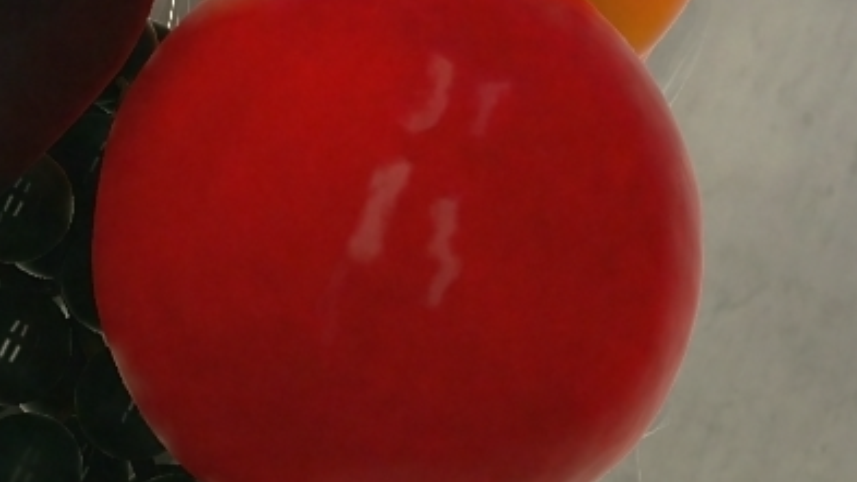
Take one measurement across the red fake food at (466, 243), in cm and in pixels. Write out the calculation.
Physical span ~ 6.9 cm
Opposite edges: (92, 243), (702, 243)
Span in pixels = 702 - 92 = 610 px
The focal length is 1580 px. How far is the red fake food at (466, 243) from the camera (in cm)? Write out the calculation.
Depth = focal length * physical span / span in pixels = 1580 * 6.9 / 610 = 17.9 cm
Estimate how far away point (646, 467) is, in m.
0.27
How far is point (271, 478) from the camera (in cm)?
17.5
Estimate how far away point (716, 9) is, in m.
0.29
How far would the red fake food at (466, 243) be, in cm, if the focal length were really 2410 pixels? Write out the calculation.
Depth = focal length * physical span / span in pixels = 2410 * 6.9 / 610 = 27.3 cm
